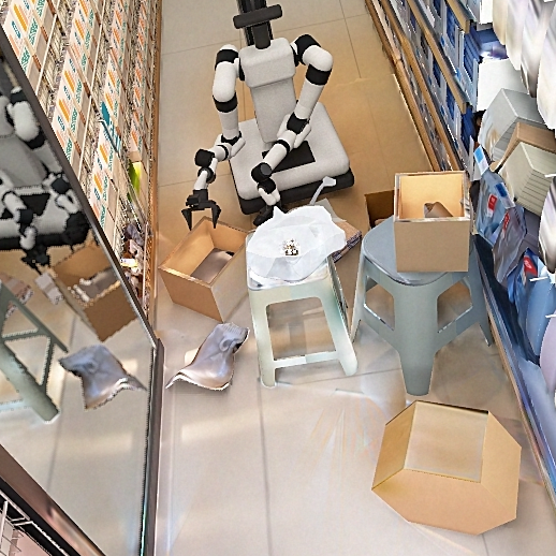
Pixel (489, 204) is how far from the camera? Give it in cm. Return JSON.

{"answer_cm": 226}

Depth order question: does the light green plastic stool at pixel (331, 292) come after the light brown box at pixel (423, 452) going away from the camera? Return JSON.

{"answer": true}

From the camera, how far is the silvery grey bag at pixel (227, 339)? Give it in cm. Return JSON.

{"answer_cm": 251}

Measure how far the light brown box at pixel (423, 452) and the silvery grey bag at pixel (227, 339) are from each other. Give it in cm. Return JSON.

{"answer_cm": 94}

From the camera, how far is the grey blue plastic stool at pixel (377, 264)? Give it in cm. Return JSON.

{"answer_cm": 206}

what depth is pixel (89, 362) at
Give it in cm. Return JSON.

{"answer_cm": 185}

